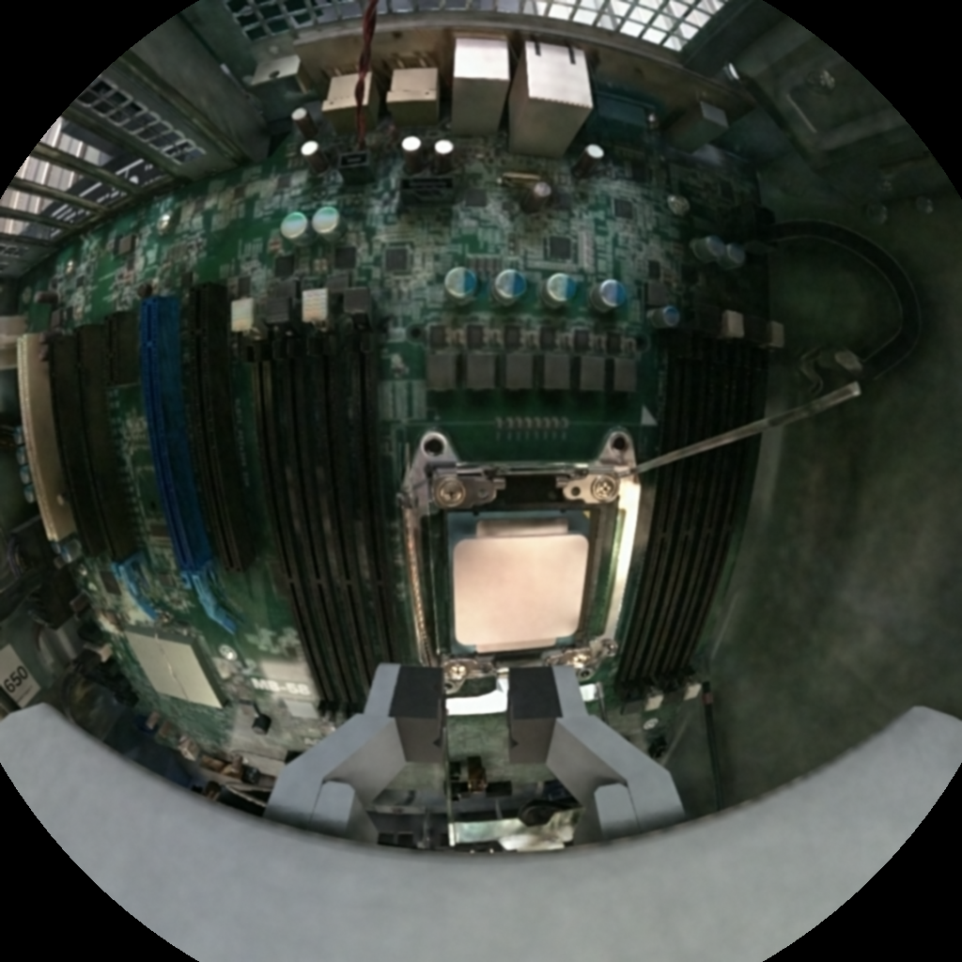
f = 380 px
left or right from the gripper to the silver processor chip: Right.
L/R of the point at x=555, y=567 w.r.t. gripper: Right.
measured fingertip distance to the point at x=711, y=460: 0.103 m.
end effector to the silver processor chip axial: 0.037 m.
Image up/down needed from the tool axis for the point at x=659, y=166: Up.
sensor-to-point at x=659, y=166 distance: 0.087 m.
